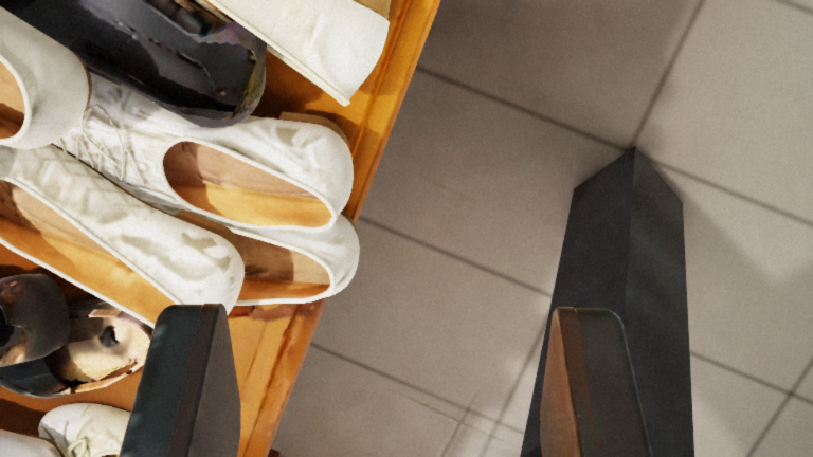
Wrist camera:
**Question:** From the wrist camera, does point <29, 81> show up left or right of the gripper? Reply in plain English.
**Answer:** Left!

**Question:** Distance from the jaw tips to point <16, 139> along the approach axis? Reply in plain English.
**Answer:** That'd be 13.2 inches.

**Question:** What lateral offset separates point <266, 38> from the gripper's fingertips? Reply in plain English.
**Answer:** 3.0 inches to the left, approximately.

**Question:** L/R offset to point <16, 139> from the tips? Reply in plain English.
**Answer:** For point <16, 139>: 7.8 inches to the left.

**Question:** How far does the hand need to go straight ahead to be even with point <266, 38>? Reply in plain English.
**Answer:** Roughly 15.7 inches.

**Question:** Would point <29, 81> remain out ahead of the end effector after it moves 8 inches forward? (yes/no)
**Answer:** yes

